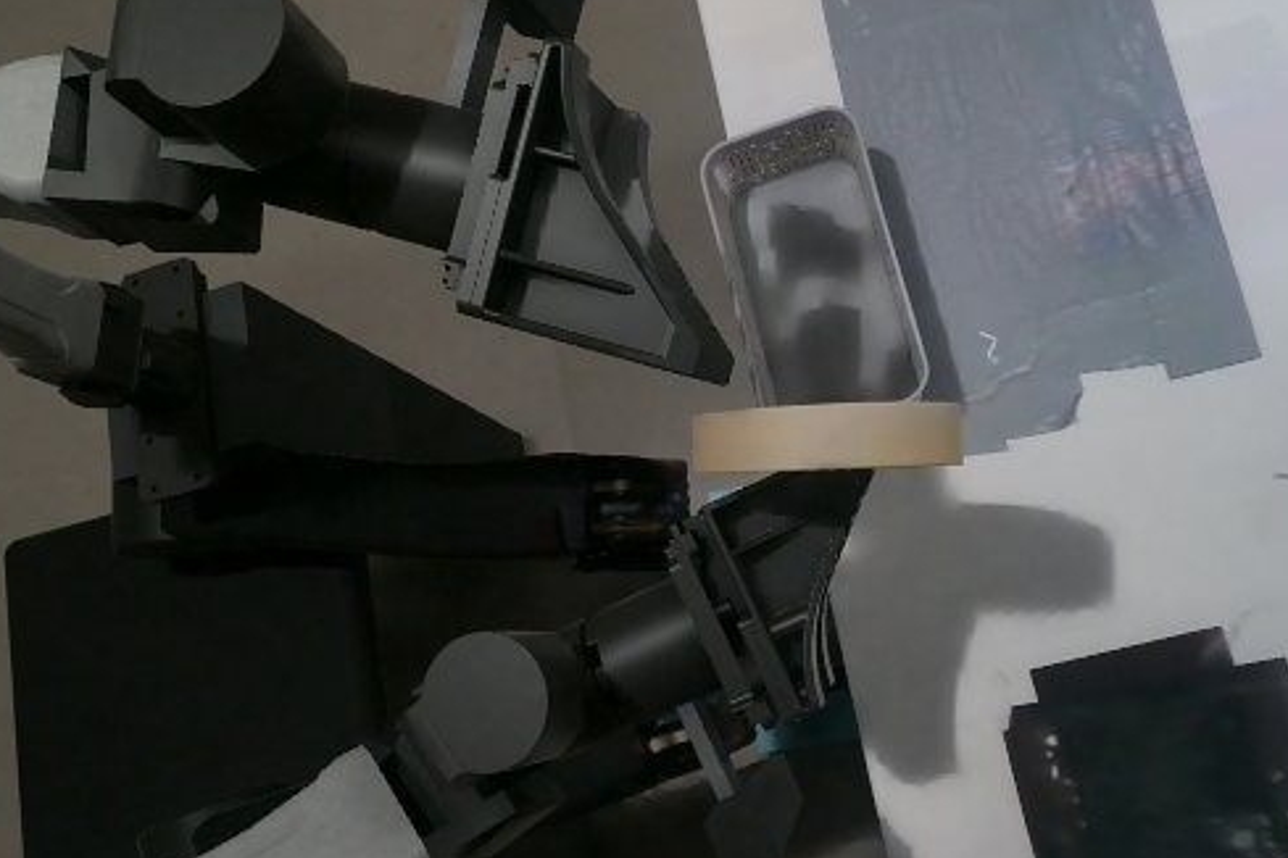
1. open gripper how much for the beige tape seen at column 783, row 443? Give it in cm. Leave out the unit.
2.4
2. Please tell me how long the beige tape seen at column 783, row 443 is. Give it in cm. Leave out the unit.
10.4
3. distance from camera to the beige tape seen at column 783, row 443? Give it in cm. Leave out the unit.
42.8
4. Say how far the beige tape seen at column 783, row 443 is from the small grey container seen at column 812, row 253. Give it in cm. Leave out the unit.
30.4
